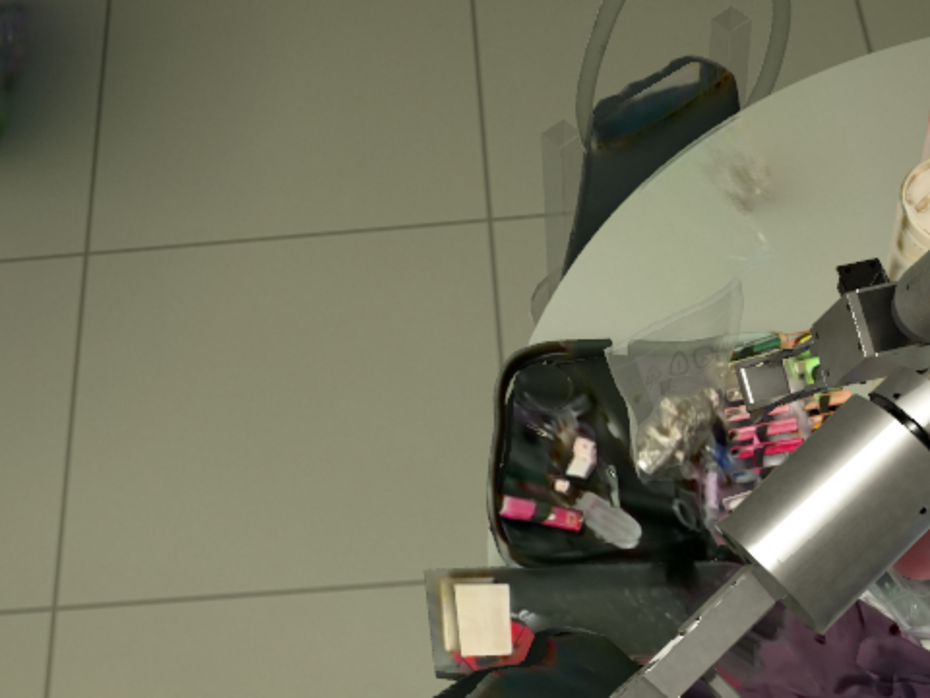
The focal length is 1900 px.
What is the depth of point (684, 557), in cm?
156.0
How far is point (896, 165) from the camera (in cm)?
181.0
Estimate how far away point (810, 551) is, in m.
0.89
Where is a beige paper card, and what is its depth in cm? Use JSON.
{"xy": [493, 638], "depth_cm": 151.8}
